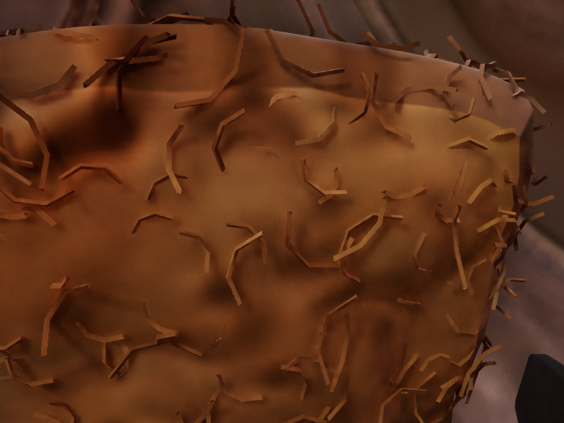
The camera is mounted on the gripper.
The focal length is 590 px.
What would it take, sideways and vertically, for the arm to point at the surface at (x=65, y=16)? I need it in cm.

3.9 to the left; 6.3 up

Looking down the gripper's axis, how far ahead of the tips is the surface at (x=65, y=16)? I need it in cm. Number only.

2.0

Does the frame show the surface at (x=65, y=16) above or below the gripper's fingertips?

above

